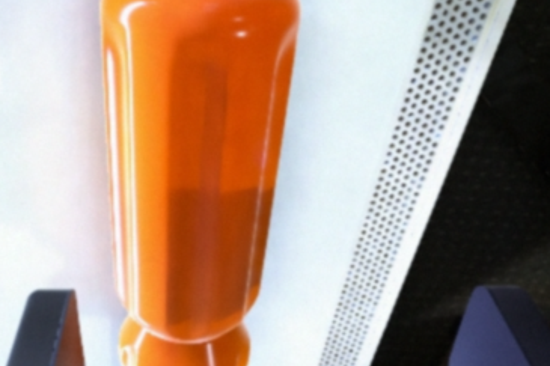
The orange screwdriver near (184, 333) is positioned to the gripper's left.
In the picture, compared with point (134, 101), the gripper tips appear lower.
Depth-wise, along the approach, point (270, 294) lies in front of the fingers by 3.6 centimeters.
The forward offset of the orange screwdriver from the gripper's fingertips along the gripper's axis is 0.8 centimeters.
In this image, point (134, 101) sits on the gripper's left.
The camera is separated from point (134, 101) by 8.9 centimeters.
